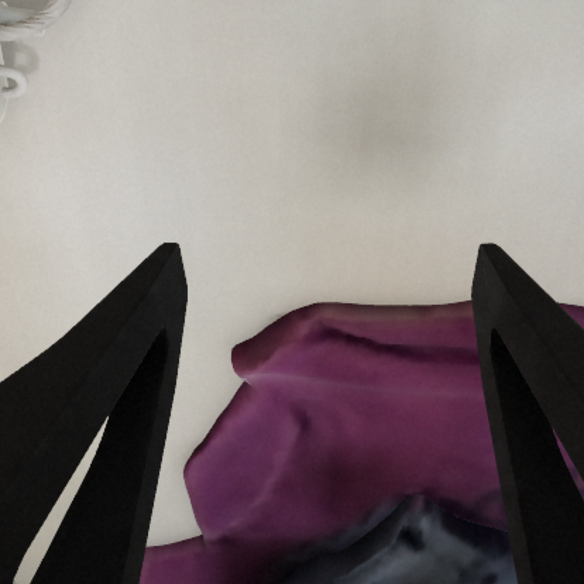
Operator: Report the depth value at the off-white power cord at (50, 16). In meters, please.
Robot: Approximately 0.211 meters.
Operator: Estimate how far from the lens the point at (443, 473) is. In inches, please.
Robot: That's 17.4 inches.
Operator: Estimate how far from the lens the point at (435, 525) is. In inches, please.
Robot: 18.2 inches.
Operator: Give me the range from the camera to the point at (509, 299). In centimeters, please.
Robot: Roughly 9.6 centimeters.
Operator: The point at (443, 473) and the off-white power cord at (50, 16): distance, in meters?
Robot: My estimate is 0.362 meters.
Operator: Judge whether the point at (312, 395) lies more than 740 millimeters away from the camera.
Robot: nope
